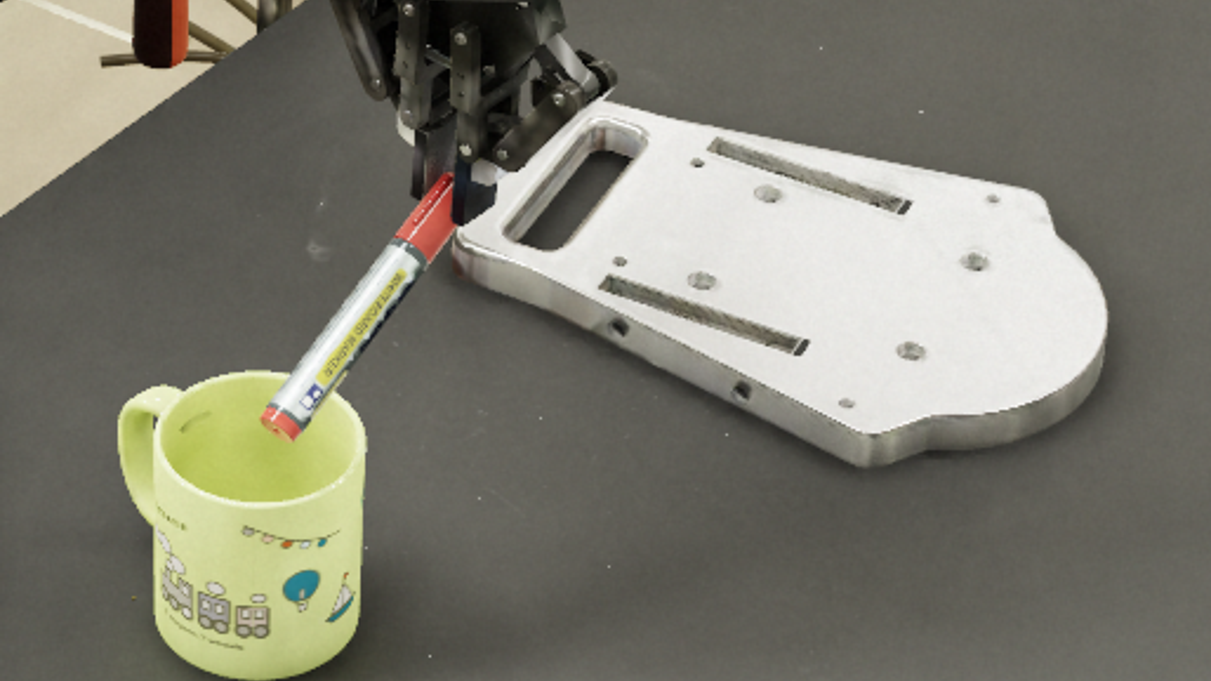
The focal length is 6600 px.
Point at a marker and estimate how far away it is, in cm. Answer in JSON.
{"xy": [300, 397], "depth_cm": 261.5}
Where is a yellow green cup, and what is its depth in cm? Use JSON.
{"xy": [288, 587], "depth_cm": 266.3}
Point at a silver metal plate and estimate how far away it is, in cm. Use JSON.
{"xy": [884, 309], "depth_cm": 288.1}
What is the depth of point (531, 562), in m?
2.763
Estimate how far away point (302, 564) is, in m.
2.659
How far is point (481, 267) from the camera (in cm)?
289.7
